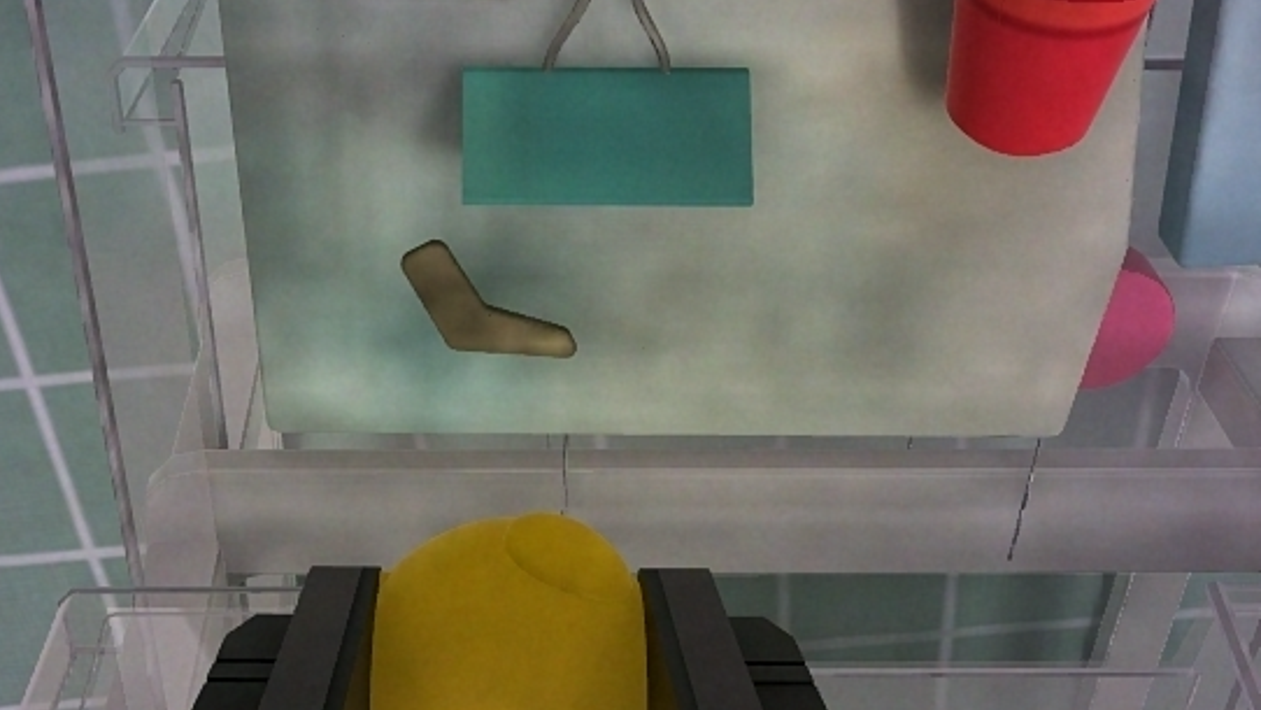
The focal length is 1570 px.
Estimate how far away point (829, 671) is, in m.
0.195
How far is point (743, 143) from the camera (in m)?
0.205
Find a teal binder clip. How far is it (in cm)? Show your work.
Location: (529, 129)
Edge pixels: (463, 75), (748, 75)
Span in pixels = 748 - 463 = 285 px
Real span ≈ 3.7 cm
Depth = focal length * real span / span in pixels = 1570 * 3.7 / 285 = 20.4 cm
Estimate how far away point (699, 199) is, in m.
0.203
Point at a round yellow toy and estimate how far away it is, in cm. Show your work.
Location: (471, 659)
Edge pixels: (370, 693), (646, 693)
Span in pixels = 646 - 370 = 276 px
Real span ≈ 2.5 cm
Depth = focal length * real span / span in pixels = 1570 * 2.5 / 276 = 14.2 cm
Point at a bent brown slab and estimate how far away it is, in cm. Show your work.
Location: (445, 296)
Edge pixels: (400, 262), (533, 355)
Span in pixels = sqrt((533 - 400)^2 + (355 - 262)^2) = 162 px
Real span ≈ 2.5 cm
Depth = focal length * real span / span in pixels = 1570 * 2.5 / 162 = 24.2 cm
